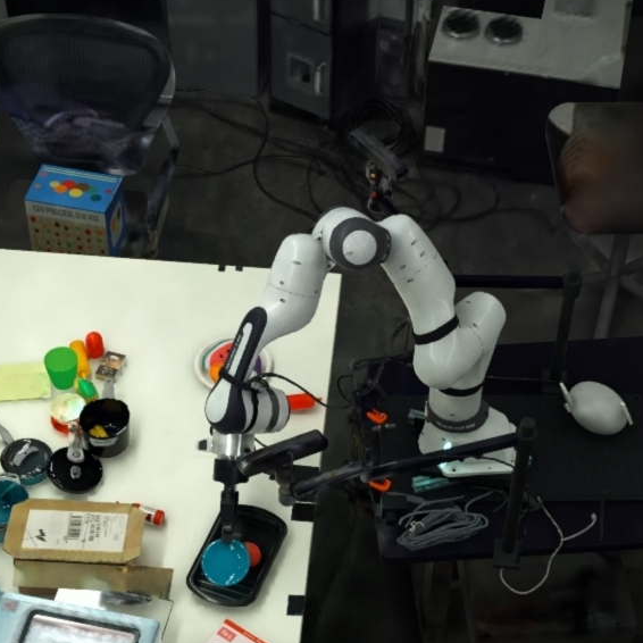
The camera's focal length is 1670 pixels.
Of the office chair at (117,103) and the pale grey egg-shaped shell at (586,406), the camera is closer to the pale grey egg-shaped shell.
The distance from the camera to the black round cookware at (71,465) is 3.64 m.
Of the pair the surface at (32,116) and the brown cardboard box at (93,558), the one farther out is the surface at (32,116).
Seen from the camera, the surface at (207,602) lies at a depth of 3.45 m.
